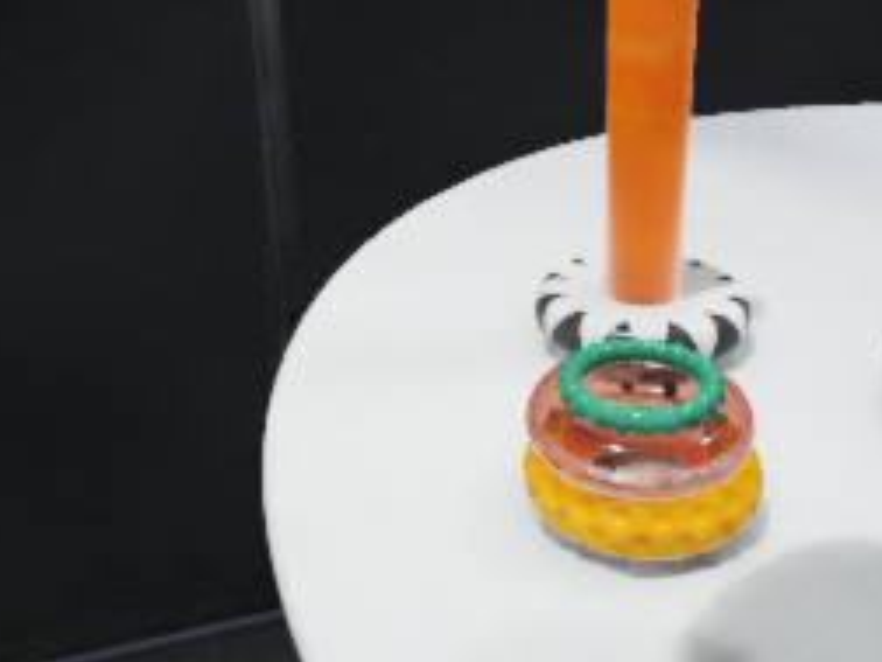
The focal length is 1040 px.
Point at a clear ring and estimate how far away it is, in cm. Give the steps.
Position in the image: (610, 464)
Opposite edges: (525, 426), (755, 441)
Apparent size = sqrt((755 - 525)**2 + (441 - 426)**2) = 230 px
Actual size ~ 8.0 cm
Depth = focal length * actual size / apparent size = 1040 * 8.0 / 230 = 36.2 cm
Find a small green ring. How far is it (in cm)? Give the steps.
Position in the image: (568, 383)
Opposite edges: (557, 377), (724, 395)
Apparent size = sqrt((724 - 557)**2 + (395 - 377)**2) = 168 px
Actual size ~ 5.9 cm
Depth = focal length * actual size / apparent size = 1040 * 5.9 / 168 = 36.5 cm
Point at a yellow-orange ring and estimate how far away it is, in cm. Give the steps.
Position in the image: (565, 499)
Opposite edges: (528, 496), (759, 507)
Apparent size = sqrt((759 - 528)**2 + (507 - 496)**2) = 231 px
Actual size ~ 8.1 cm
Depth = focal length * actual size / apparent size = 1040 * 8.1 / 231 = 36.5 cm
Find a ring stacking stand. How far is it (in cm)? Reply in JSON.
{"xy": [649, 288], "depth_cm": 48.9}
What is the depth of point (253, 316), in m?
1.637
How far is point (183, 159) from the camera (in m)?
1.524
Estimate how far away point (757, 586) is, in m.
0.345
